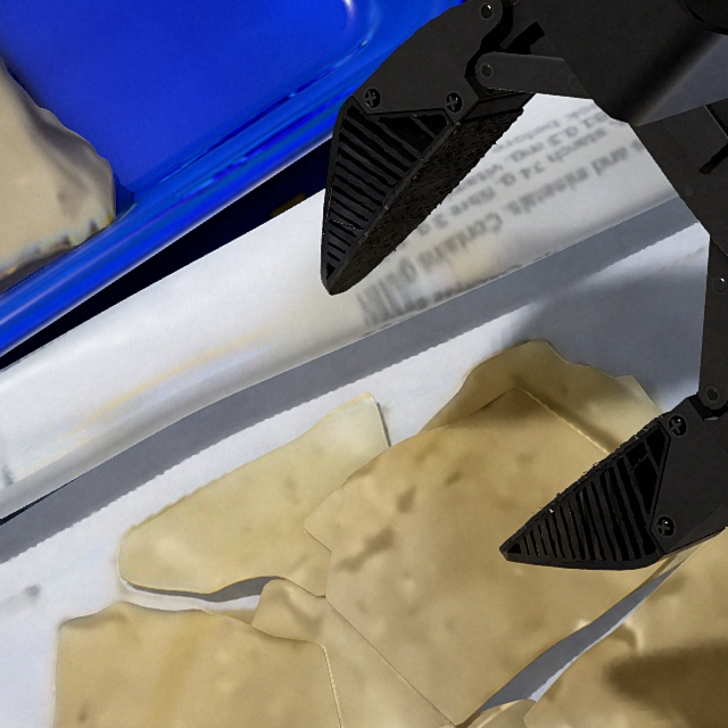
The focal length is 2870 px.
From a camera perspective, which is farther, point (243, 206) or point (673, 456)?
point (243, 206)

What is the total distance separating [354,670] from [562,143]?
15.3cm

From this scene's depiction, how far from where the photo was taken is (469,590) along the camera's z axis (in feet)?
2.50

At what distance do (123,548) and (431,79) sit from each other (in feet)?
0.57

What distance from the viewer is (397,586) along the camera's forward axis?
76.2 centimetres

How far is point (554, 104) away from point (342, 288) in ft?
0.32

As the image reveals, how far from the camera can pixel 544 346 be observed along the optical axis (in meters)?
0.79

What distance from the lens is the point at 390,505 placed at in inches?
30.25

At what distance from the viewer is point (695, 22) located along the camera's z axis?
0.49 m

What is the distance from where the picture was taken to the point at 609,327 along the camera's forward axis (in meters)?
0.80

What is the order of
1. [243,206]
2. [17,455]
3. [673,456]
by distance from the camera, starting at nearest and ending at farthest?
[673,456], [17,455], [243,206]

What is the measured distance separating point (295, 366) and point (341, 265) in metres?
0.07

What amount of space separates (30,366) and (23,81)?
0.315 feet

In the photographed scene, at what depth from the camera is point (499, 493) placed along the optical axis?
30.46 inches

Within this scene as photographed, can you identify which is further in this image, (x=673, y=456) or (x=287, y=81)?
(x=287, y=81)

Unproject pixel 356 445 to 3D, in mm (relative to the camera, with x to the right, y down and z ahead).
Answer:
(-2, 22, 781)

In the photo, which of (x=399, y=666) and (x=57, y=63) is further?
(x=57, y=63)

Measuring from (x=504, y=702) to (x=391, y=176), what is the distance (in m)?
0.16

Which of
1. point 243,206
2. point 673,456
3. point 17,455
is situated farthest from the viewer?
point 243,206

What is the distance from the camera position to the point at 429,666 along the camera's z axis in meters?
0.76

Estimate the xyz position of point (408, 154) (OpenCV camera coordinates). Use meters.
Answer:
(0.011, -0.050, 0.689)

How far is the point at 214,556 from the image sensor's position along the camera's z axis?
77.3cm

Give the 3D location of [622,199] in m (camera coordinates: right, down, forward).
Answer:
(0.071, -0.045, 0.783)
